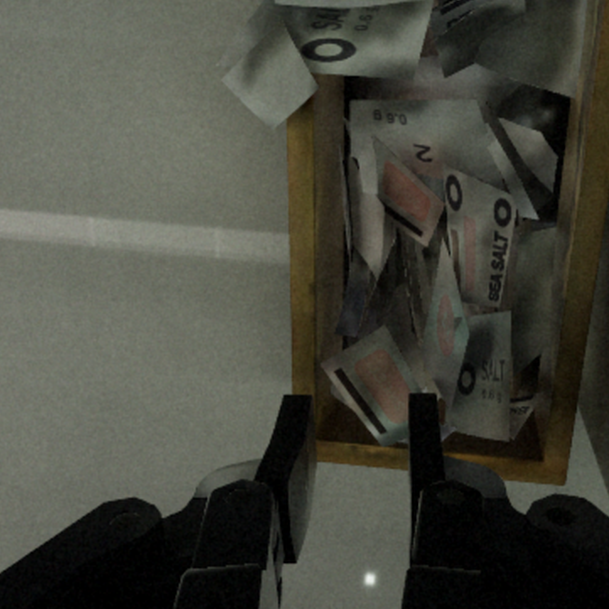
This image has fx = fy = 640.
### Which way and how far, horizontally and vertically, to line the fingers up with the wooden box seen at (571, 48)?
right by 0.056 m and up by 0.085 m

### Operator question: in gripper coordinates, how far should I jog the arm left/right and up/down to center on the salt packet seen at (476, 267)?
right by 0.033 m and up by 0.027 m

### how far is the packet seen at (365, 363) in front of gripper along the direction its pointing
0.041 m

